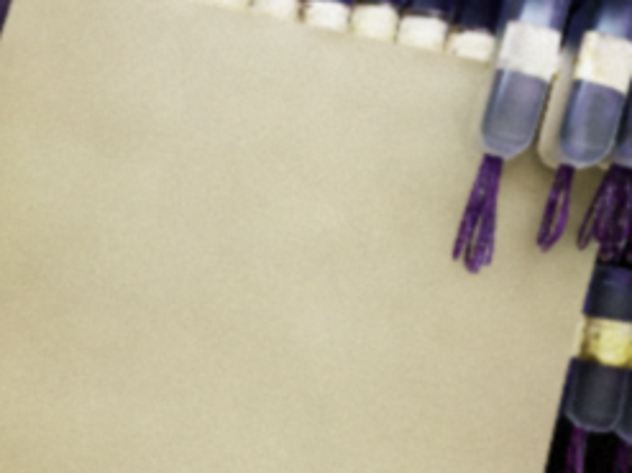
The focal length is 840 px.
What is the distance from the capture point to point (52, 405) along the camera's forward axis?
0.442 m

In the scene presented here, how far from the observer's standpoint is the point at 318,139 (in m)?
0.435

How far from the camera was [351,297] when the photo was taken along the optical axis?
17.10 inches

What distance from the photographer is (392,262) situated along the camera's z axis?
1.421 ft

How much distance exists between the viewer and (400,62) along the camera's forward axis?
0.433 m

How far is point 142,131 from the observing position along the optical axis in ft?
1.443

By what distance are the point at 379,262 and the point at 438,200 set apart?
0.044 meters

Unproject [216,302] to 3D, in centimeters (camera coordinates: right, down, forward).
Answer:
(-5.0, 3.3, 43.8)

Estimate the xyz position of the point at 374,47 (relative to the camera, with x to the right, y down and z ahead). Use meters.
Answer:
(0.031, -0.100, 0.434)

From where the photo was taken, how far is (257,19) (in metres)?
0.437

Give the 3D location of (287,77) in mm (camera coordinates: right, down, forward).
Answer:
(-14, -84, 436)

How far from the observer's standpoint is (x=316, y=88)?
435 millimetres

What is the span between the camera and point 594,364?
1.417 feet
